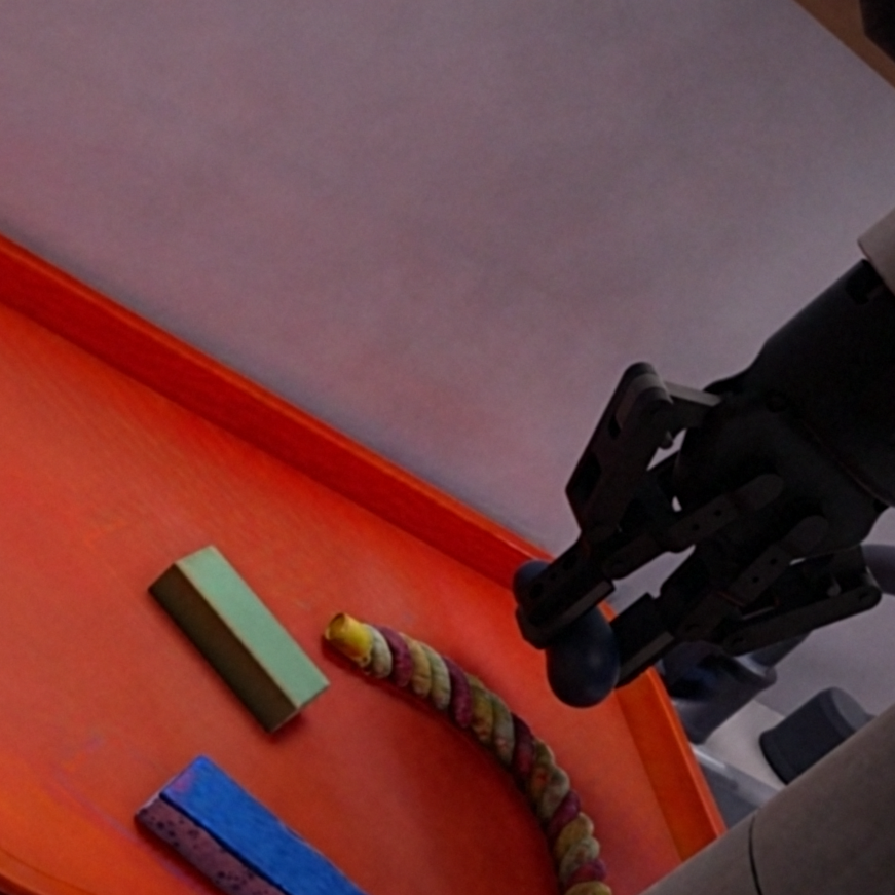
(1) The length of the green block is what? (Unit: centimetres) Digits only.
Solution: 6.1
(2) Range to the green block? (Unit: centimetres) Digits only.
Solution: 66.1
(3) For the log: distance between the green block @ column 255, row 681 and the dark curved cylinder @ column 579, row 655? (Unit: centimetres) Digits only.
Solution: 13.3
